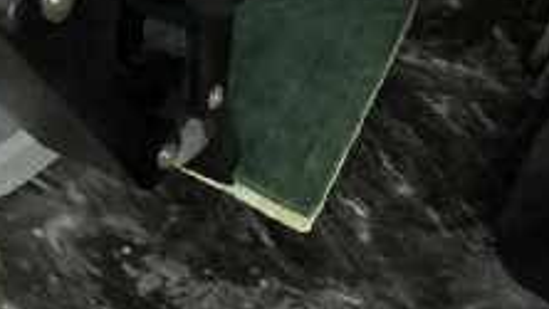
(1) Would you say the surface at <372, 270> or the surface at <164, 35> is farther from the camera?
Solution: The surface at <372, 270> is the more distant one.
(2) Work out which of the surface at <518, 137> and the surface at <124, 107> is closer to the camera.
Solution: The closer one is the surface at <124, 107>.
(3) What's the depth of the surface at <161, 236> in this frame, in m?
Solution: Around 0.237m.
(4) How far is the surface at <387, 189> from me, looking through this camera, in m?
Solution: The surface at <387, 189> sits about 0.249m away.
